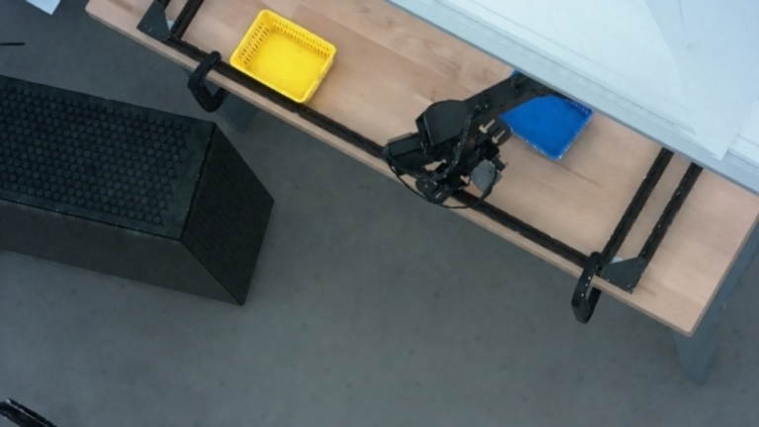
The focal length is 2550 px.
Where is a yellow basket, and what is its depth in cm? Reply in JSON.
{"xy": [278, 69], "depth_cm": 441.6}
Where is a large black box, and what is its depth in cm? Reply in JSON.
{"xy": [151, 184], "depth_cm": 468.6}
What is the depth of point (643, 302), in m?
4.202
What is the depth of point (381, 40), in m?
4.402
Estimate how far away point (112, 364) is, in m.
5.200
